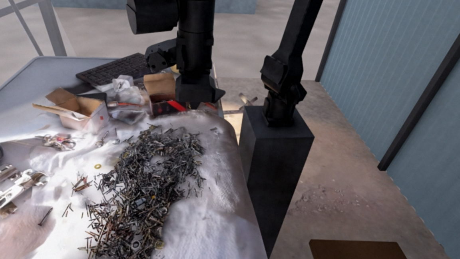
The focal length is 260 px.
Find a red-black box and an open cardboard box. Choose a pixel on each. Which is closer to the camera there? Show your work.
Red-black box: at (159, 92), depth: about 68.0 cm
Open cardboard box: at (64, 101), depth: about 58.1 cm
Compare the depths: 58.1 < 68.0
Answer: open cardboard box
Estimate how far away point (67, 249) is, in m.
0.370
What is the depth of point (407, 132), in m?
1.535
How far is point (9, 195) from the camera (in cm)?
42.6
